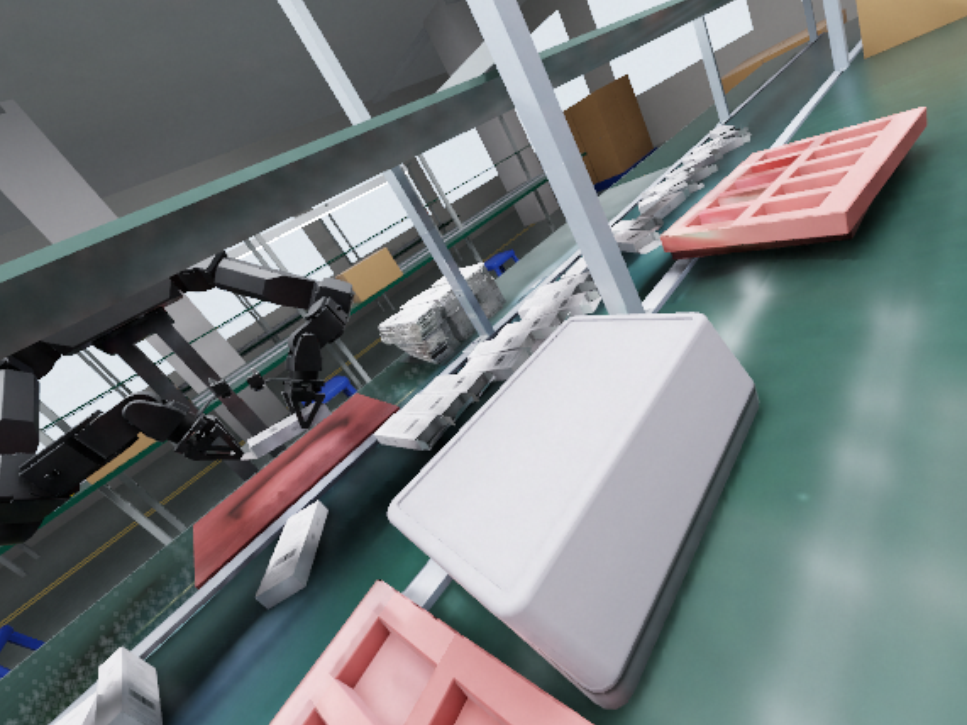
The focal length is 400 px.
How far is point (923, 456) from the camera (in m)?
0.317
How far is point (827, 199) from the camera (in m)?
0.596
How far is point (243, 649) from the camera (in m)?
0.522
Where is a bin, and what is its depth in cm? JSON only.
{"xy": [525, 524], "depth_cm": 31.4}
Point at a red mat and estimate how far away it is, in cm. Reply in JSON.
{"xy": [332, 442], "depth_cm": 94.0}
